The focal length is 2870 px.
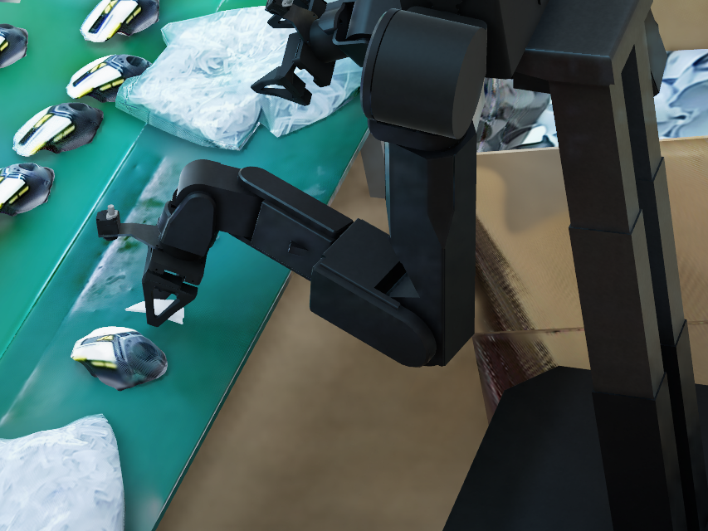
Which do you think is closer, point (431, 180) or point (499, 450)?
point (431, 180)

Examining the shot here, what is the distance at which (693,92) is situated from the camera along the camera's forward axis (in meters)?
4.045

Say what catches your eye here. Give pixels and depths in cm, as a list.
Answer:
- computer mouse (85, 120): 379.6 cm

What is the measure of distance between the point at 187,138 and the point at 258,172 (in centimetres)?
40.3

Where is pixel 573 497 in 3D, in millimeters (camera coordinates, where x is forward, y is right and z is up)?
(3837, 293, -310)

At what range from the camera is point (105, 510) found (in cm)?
323.3

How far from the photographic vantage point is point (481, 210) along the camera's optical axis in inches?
152.76

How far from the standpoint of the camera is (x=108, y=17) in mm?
3948

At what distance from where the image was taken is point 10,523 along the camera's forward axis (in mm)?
3232

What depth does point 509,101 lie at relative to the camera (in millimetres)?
4091

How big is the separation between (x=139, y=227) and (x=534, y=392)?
31.50 inches

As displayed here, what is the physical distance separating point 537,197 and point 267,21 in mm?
438

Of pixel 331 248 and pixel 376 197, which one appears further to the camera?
pixel 376 197

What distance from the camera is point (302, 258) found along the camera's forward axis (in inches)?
131.37

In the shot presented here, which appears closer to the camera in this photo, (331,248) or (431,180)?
(431,180)

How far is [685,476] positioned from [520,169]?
1.548 ft

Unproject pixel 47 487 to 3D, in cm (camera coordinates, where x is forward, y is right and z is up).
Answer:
(324.9, -34.7, -25.1)

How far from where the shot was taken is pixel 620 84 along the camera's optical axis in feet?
10.432
